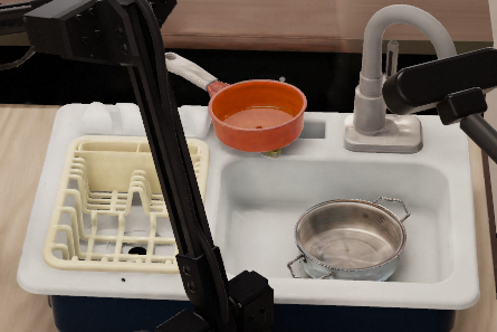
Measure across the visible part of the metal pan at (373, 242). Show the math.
Physical span ≈ 10.0 cm
Edges: (293, 235), (406, 240)
Apparent span = √((406 − 293)² + (240 − 235)²) = 113 px
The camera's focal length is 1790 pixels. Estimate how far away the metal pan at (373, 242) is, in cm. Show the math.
Depth = focal length × physical span ÷ apparent span = 1790 × 10.0 ÷ 113 = 158.4 cm
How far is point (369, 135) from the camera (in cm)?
166.7
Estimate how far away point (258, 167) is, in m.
1.663
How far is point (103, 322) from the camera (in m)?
1.554
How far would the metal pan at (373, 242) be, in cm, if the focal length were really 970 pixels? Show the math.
Depth = focal length × physical span ÷ apparent span = 970 × 10.0 ÷ 113 = 85.8 cm
